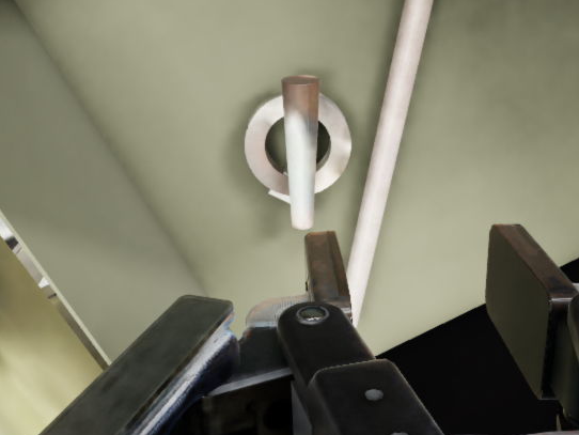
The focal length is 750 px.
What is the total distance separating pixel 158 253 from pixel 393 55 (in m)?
0.188

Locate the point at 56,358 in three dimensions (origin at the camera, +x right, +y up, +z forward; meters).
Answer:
(-0.152, -0.092, 0.490)

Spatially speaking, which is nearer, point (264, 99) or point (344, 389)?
point (344, 389)

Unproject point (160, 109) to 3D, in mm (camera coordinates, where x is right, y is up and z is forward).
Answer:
(-81, 68, 473)

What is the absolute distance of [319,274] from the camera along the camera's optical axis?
0.143 metres

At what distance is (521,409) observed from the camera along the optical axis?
1.366 ft

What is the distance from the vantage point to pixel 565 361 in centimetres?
13.1

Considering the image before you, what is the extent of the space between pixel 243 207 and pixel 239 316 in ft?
0.266

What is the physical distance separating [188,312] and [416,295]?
0.418 m

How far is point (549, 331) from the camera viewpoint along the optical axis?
0.134 metres

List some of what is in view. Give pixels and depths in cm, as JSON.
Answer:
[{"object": "long pinkish-grey rod", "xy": [389, 149], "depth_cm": 46.3}, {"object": "short tapered rod", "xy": [298, 94], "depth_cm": 42.7}]

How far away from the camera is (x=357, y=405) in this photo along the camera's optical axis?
93 mm

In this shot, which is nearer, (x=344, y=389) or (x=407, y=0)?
(x=344, y=389)

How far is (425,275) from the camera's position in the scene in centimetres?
51.5

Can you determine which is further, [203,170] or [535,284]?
[203,170]

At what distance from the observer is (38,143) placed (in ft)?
1.259

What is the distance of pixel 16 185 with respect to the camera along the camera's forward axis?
1.118 ft

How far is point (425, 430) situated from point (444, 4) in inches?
15.82
